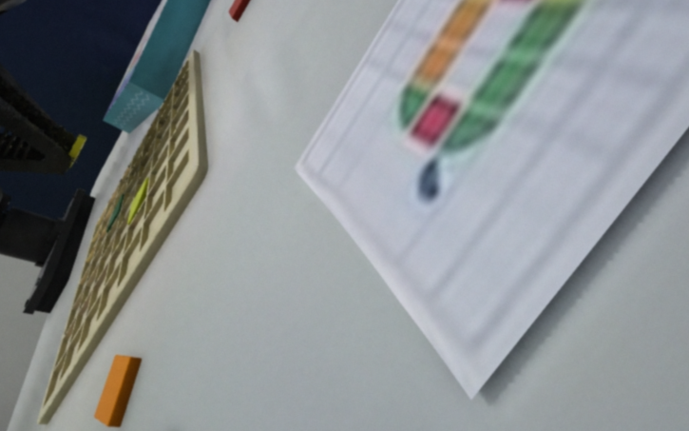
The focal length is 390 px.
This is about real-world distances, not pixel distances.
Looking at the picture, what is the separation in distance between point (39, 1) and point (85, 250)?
401mm

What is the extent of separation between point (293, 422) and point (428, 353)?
0.036 meters

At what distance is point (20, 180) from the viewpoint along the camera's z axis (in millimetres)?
710

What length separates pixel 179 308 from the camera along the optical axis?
151 millimetres

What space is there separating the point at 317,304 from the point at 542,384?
1.95 inches

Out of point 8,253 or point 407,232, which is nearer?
point 407,232

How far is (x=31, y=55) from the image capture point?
1.985ft

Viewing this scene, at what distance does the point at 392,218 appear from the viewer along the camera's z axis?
7.8 cm

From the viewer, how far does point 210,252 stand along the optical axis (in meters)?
0.148

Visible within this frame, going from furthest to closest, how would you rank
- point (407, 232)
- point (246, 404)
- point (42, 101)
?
point (42, 101)
point (246, 404)
point (407, 232)

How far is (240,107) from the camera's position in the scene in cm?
18.9

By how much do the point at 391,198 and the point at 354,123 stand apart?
3.0cm

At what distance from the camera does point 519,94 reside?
0.065m

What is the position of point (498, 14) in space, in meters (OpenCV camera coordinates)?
(0.031, -0.040, 0.077)

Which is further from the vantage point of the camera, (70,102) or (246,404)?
(70,102)

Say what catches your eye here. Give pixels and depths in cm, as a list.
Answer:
- orange square tile (121, 379): 15.7 cm
- wooden grid board (109, 289): 25.2 cm
- toy box (128, 104): 44.8 cm
- yellow quarter circle tile (135, 206): 26.6 cm
- red square tile (236, 14): 26.8 cm

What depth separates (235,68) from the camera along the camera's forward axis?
22.7 cm

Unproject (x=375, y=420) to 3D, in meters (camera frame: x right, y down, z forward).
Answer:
(0.005, 0.034, 0.064)
